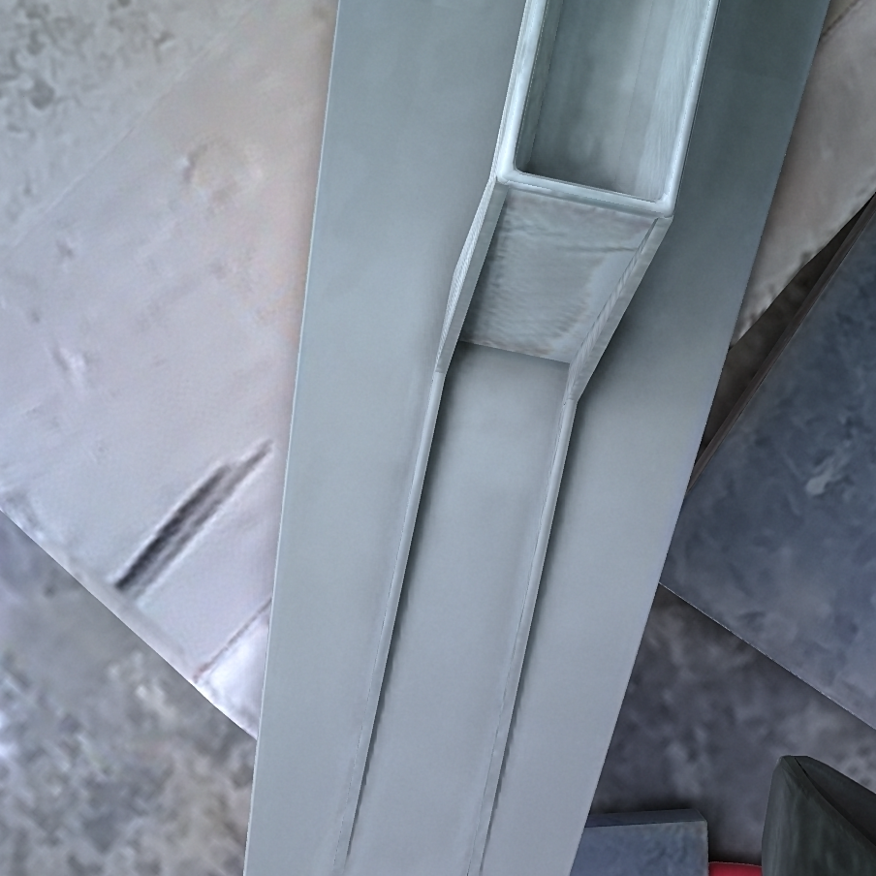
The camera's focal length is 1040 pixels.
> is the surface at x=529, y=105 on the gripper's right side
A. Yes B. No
A
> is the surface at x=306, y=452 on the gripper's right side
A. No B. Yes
A
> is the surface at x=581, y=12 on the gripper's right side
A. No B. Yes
B
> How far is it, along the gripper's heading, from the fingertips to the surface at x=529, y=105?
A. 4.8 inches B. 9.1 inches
A
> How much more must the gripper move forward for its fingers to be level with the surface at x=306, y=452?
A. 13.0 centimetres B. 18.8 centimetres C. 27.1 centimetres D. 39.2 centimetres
A
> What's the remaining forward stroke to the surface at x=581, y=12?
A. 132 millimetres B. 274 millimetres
A
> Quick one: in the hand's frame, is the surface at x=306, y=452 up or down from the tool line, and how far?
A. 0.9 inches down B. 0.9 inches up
A
